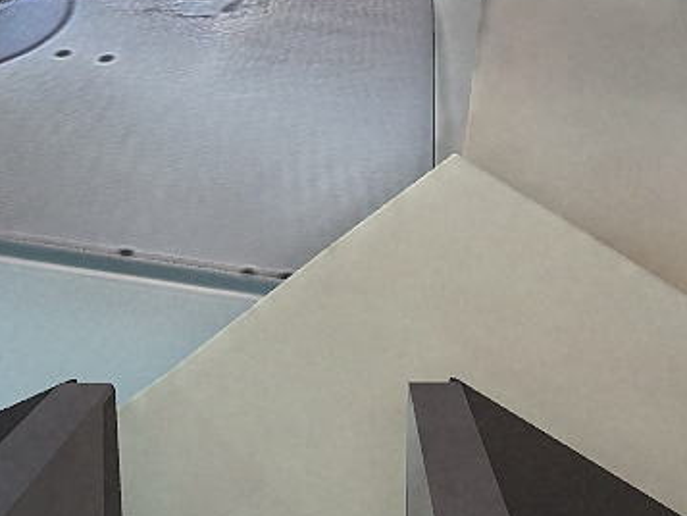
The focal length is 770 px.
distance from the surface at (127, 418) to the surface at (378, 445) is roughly 4 centimetres
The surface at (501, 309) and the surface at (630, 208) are 4 centimetres apart.
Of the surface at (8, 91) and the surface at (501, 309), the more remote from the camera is the surface at (8, 91).
